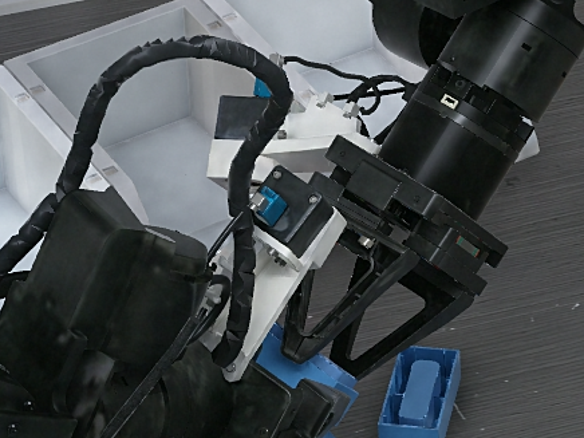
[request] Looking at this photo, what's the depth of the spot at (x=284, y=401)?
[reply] 1.63 m
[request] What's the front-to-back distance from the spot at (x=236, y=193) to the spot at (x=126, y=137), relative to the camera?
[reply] 0.52 m
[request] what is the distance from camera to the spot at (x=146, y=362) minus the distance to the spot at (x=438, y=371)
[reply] -0.36 m
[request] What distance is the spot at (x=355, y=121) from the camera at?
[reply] 1.77 m
